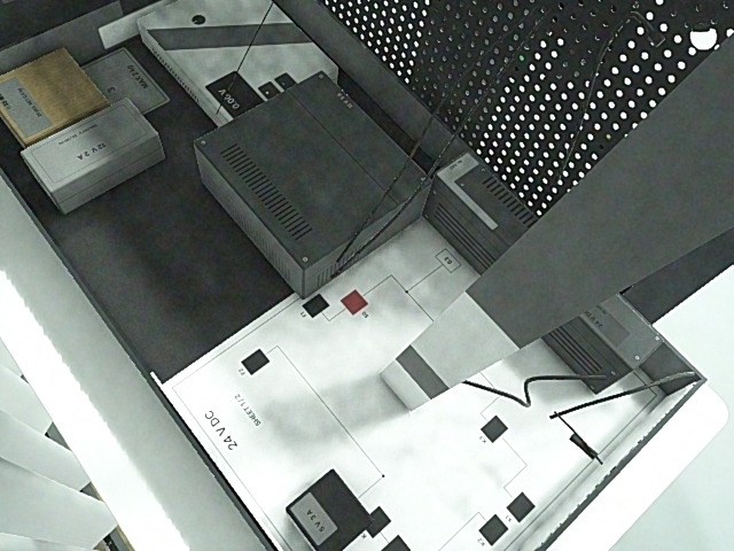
Question: Depth reading at the spot at pixel (423, 38) in cm?
Answer: The spot at pixel (423, 38) sits about 80.6 cm away.

Question: What's the depth of the spot at pixel (538, 217) in this frame in cm?
Answer: Roughly 75.4 cm from the viewpoint.

Question: Which is the far one, the spot at pixel (536, 327) or the spot at pixel (588, 66)?
Answer: Farther: the spot at pixel (588, 66)

Question: I'd like the distance from the camera to the spot at pixel (86, 127). Use cm.
Answer: Close to 76.5 cm.

Question: Measure the spot at pixel (538, 217) to the spot at pixel (86, 127), straight line. Use cm.
Answer: 54.2 cm

Question: How far off is the spot at pixel (194, 64) from whoever took this picture in cm?
Answer: 83.6 cm.

